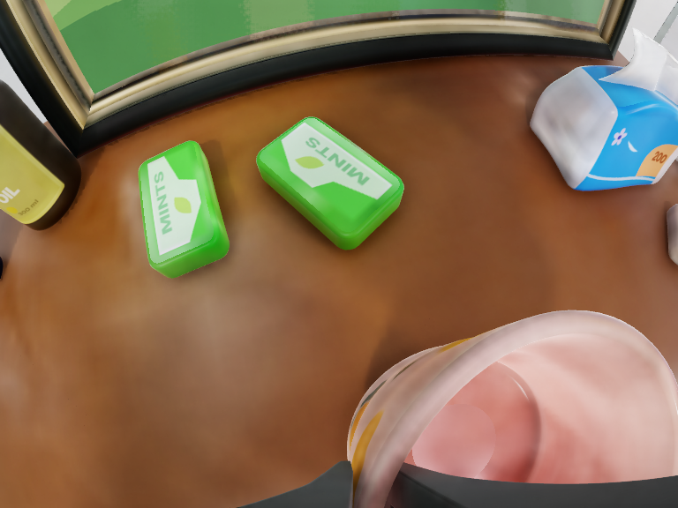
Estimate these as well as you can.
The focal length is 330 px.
How far is the small green box at (305, 169) to the blue tissue pack at (591, 138)?
A) 36.8 cm
B) 18.8 cm
B
How far back from the lens is the small green box at (305, 169)?
A) 19.0 cm
B) 66.7 cm
C) 28.9 cm
D) 43.9 cm
A
which one closer to camera, the spot at pixel (563, 3) or the blue tissue pack at (591, 138)?
A) the blue tissue pack at (591, 138)
B) the spot at pixel (563, 3)
A
